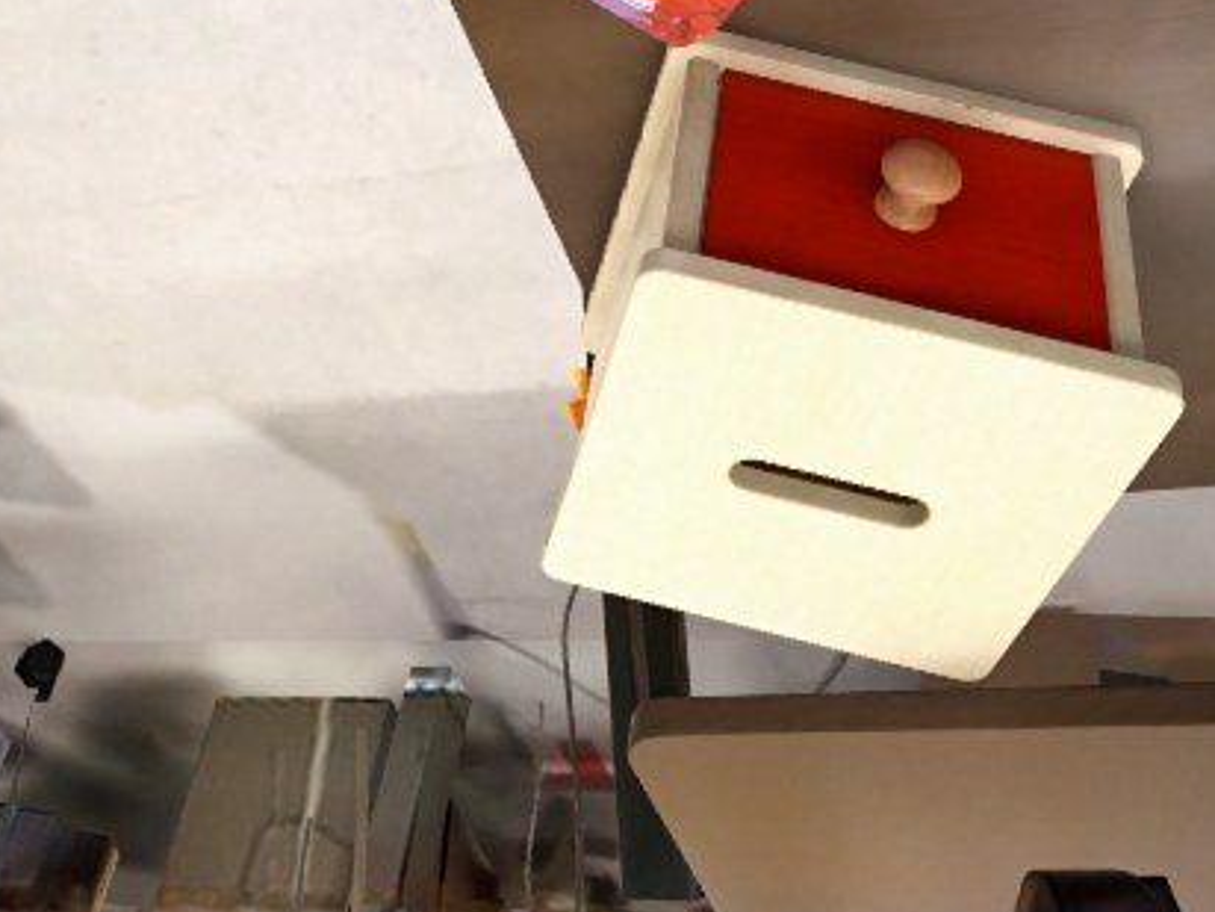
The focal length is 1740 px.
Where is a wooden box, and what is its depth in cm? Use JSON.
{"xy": [951, 267], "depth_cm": 48.8}
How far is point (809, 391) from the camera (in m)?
0.482
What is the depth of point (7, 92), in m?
1.643
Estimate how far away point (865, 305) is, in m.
0.462
